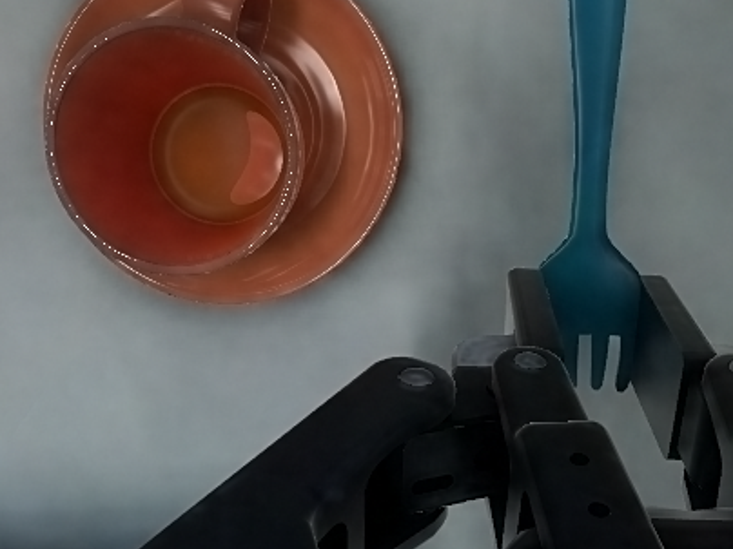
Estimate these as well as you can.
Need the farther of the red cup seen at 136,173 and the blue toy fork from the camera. the red cup
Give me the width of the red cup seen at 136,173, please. about 5.7 cm
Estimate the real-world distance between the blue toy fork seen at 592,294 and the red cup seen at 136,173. about 12.9 cm
